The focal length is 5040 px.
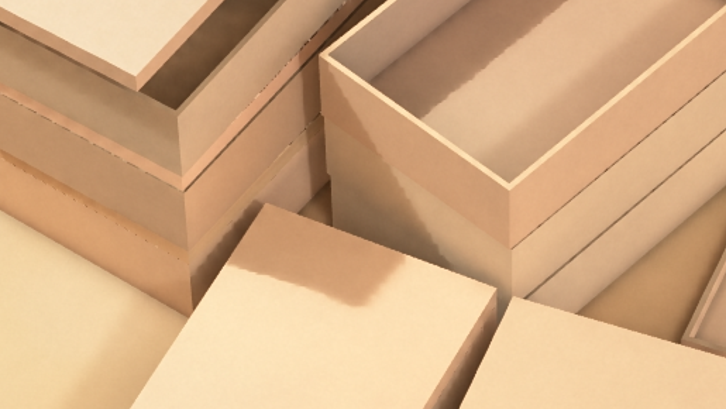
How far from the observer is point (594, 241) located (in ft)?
15.00

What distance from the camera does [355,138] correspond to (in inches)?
179.09

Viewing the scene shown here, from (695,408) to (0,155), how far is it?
2.307 ft

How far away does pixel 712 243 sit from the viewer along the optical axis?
4674 millimetres

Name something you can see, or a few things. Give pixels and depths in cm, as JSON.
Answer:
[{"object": "light beige box", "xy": [0, 112], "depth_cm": 458.8}]

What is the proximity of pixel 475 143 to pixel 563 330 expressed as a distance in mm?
193

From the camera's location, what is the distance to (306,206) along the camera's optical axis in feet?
15.47

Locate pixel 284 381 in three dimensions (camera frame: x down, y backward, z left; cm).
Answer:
(15.6, -445.2, 7.0)

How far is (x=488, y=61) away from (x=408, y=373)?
0.32 metres

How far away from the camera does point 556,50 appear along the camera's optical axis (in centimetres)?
460.9

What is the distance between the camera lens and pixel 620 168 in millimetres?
4538

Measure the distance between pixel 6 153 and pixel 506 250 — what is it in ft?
1.62

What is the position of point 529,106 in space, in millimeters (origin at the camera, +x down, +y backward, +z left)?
(-89, -4566, -151)

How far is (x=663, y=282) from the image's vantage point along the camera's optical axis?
4.64m

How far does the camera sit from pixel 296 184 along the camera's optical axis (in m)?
4.68
